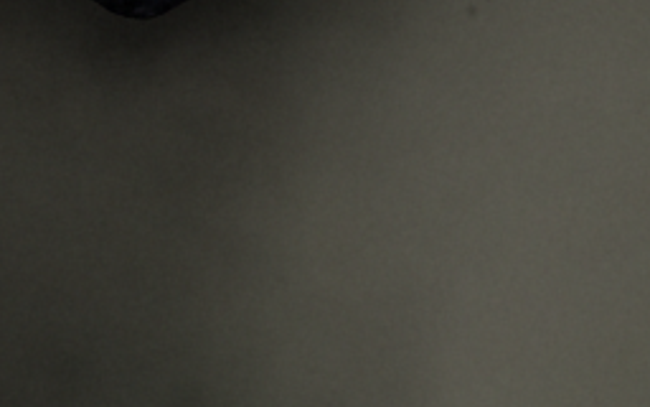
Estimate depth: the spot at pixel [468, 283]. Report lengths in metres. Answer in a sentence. I'd say 0.202 m.
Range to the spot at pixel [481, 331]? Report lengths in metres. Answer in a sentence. That's 0.202 m.
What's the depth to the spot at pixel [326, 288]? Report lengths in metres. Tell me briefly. Depth: 0.200 m.
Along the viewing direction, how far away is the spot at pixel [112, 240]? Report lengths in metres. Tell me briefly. About 0.197 m.
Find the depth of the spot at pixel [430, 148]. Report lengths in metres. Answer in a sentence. Its depth is about 0.201 m.
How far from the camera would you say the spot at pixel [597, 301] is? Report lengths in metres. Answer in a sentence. I'd estimate 0.203 m.
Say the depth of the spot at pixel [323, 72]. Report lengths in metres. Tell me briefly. Roughly 0.199 m.
